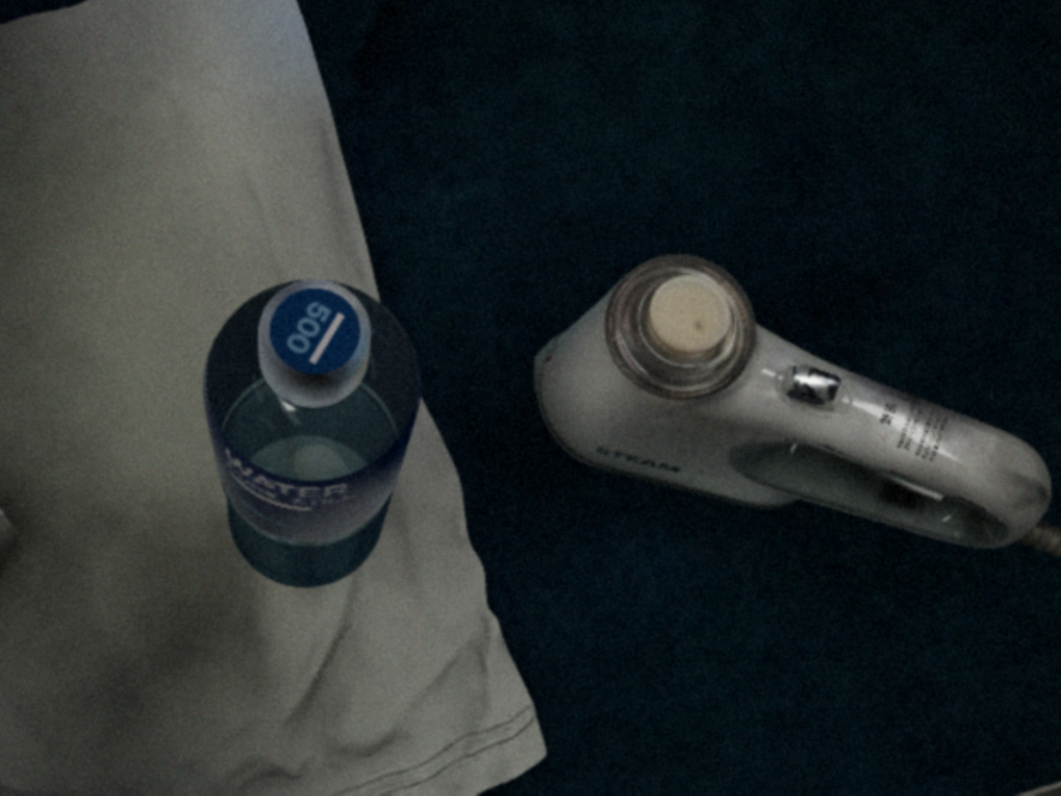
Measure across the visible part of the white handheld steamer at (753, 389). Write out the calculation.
True size ≈ 19.6 cm
Endpoints: (552, 338), (1045, 463)
Size in the image = √((1045 - 552)² + (463 - 338)²) = 509 px
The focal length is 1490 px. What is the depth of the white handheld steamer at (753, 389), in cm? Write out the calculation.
Distance from the camera = focal length × true size / size in the image = 1490 × 19.6 / 509 = 57.4 cm
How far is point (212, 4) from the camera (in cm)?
69.6
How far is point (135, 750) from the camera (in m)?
0.59
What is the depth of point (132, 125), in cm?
67.6
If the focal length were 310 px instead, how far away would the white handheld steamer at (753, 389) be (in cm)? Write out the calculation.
Distance from the camera = focal length × true size / size in the image = 310 × 19.6 / 509 = 11.9 cm
